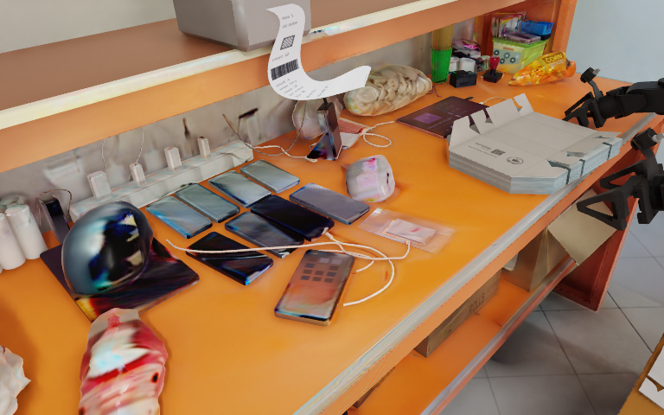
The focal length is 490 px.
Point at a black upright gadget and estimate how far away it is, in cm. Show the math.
Location: (328, 147)
Edges: (323, 159), (334, 109)
Span in the image = sqrt((334 - 323)^2 + (159 - 109)^2) = 51 px
Physical span: about 12.4 cm
Depth = focal length * physical span / span in the image = 490 * 12.4 / 51 = 119.1 cm
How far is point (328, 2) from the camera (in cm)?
107.5
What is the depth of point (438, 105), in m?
1.428
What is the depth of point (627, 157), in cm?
163.3
